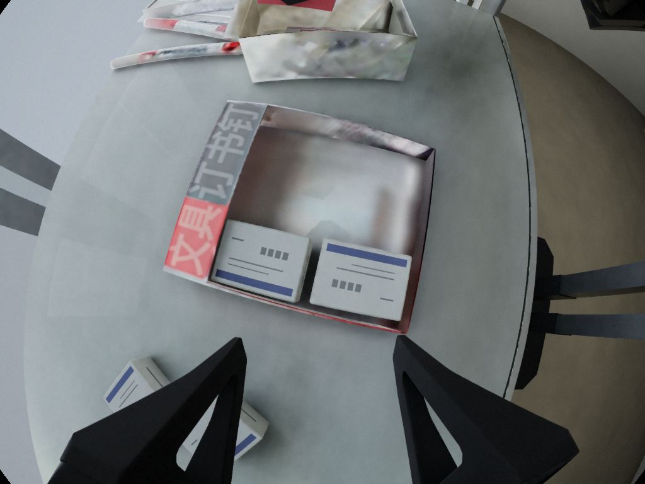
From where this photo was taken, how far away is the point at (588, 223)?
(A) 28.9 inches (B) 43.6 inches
(B)
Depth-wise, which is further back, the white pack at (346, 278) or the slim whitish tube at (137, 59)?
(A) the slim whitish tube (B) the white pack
(A)
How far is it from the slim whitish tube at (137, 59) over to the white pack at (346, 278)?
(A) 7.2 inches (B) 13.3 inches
(B)
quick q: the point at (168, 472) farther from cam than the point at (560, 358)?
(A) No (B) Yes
(A)
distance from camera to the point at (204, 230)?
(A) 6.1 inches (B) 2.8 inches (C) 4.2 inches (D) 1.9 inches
(A)
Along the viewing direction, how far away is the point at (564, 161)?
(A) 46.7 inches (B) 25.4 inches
(A)
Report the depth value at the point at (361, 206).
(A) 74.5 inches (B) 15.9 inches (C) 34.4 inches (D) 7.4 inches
(D)
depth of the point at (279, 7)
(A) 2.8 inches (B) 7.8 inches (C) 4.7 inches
(B)
